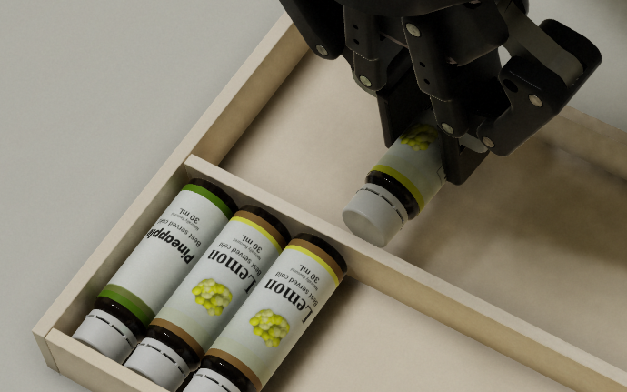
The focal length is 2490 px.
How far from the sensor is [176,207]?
0.914m

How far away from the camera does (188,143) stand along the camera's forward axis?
92.8 centimetres

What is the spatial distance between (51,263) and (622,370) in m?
0.226

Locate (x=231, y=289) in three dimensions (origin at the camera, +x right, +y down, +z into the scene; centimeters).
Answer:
(-3.0, 3.4, 89.5)

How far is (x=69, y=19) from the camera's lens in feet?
3.291

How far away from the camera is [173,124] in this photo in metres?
0.968

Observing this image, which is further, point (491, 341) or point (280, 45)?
point (280, 45)

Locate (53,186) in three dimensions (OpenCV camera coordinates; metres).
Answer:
(-0.100, -0.003, 0.959)

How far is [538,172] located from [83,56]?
7.56 inches

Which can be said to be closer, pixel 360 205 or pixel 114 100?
pixel 360 205

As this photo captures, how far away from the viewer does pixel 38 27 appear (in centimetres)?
100.3

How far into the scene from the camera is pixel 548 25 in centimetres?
81.5

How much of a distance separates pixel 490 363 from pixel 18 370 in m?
0.174

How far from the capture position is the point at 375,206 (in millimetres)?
884

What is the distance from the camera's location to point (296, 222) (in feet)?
2.970

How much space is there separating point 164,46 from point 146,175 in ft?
0.201

